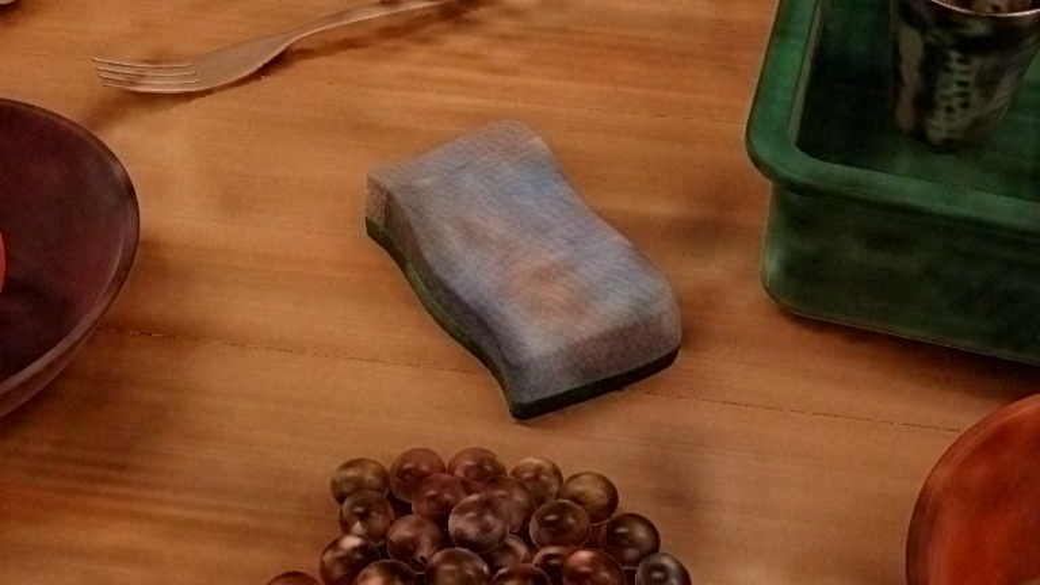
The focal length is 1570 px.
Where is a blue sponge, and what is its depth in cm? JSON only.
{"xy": [503, 270], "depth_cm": 54.7}
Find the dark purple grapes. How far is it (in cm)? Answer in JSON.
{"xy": [478, 553], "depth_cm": 47.9}
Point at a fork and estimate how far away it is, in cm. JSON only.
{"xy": [183, 71], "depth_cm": 66.6}
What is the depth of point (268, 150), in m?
0.64
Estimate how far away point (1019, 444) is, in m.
0.47
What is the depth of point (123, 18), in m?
0.70
